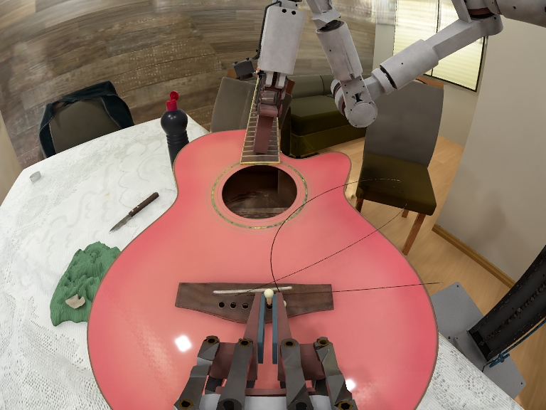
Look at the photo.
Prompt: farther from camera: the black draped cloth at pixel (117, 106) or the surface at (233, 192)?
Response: black draped cloth at pixel (117, 106)

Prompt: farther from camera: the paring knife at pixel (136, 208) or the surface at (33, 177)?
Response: surface at (33, 177)

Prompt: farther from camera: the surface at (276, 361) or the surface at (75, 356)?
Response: surface at (75, 356)

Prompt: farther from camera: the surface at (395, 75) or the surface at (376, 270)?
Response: surface at (395, 75)

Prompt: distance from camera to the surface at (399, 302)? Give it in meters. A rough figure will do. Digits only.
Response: 0.22

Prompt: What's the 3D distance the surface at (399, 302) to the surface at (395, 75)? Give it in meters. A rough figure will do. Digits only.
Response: 0.41

